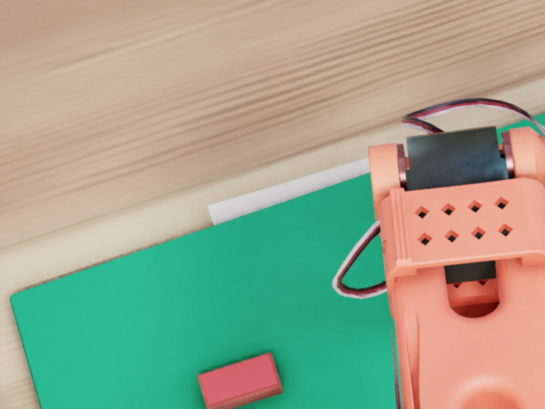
Query: Quick check: how far is the red toy brick @ (217, 394) from pixel (337, 334) (inches)? Roughly is fine.
Result: 2 in
Query: Estimate, in the real 3D scene, the distance from pixel (389, 30) to pixel (246, 346). In inches, please. Roughly is fine.
Result: 7 in
Query: From this vantage point, how far off is pixel (355, 352) (inches)? Roughly is fine.
Result: 33 in
Query: I want to know how far the red toy brick @ (217, 394) is from the camera. In inches, please. Roughly is fine.
Result: 33 in
Query: How far is pixel (337, 334) from where the picture was taken (inches)? Roughly is fine.
Result: 33 in
Query: What's the spatial distance between pixel (355, 352) and pixel (453, 70) (inches)? Roughly is fine.
Result: 6 in
Query: Find the real distance, not the image one, between pixel (228, 328) and pixel (404, 34). In inches, please. Roughly is fine.
Result: 6 in
Query: Work out how far pixel (228, 328) is from the camera's viewpoint. In inches, please. Roughly is fine.
Result: 34 in
